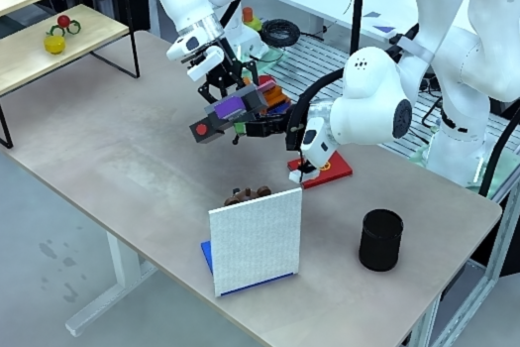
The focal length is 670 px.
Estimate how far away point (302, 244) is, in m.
1.384
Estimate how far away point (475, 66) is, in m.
1.492
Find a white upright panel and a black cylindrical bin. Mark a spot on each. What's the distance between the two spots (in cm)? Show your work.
White upright panel: at (257, 258), depth ≈ 124.9 cm
Black cylindrical bin: at (383, 252), depth ≈ 129.5 cm
Gap across the image ≈ 24.3 cm
Depth gap = 129.5 − 124.9 = 4.6 cm
Straight-line distance = √(gap across the image² + depth gap²) = √(24.3² + 4.6²) = 24.7 cm
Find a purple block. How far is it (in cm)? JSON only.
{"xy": [234, 103], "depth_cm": 126.8}
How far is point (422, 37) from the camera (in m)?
1.300
